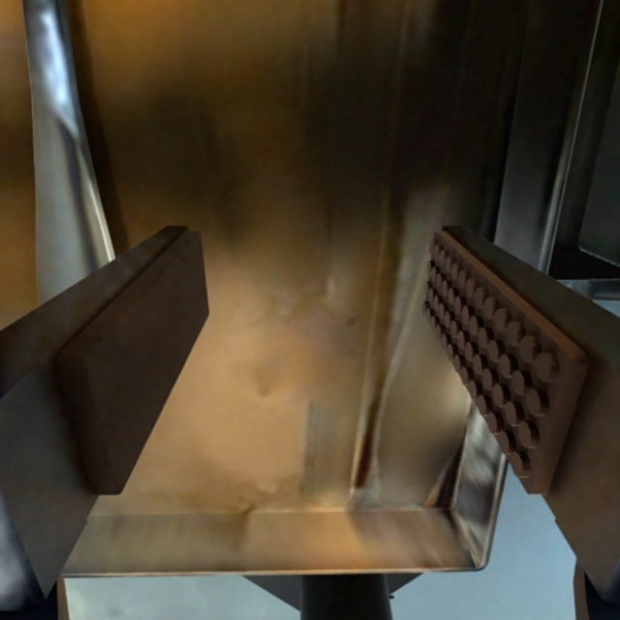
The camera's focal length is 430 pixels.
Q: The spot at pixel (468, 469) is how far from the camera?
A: It's about 5.7 inches away.
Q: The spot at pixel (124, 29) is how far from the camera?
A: It's about 3.9 inches away.
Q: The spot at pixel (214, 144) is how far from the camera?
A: It's about 4.3 inches away.
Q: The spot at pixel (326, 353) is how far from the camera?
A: It's about 5.3 inches away.
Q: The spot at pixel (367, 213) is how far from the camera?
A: It's about 4.6 inches away.
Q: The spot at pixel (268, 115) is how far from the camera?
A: It's about 4.2 inches away.
